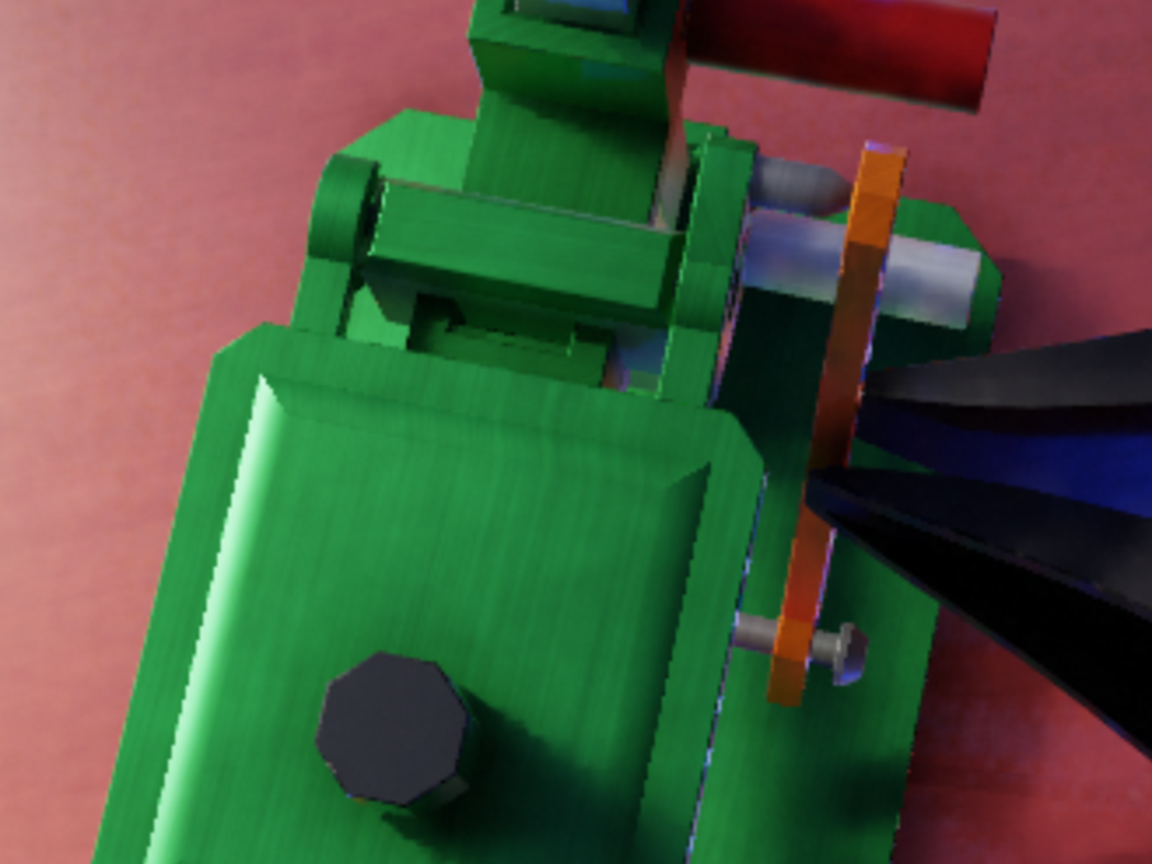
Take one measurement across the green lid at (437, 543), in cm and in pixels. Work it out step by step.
Real span ≈ 6.6 cm
Endpoints: (182, 483), (738, 615)
Span in the image = sqrt((738 - 182)^2 + (615 - 483)^2) = 571 px
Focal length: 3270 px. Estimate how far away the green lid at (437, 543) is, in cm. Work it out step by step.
Distance = focal length * real span / span in the image = 3270 * 6.6 / 571 = 37.8 cm
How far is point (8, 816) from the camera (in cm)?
53.4
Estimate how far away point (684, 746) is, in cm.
36.6
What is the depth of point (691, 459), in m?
0.373
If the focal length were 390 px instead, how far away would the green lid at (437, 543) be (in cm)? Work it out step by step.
Distance = focal length * real span / span in the image = 390 * 6.6 / 571 = 4.5 cm
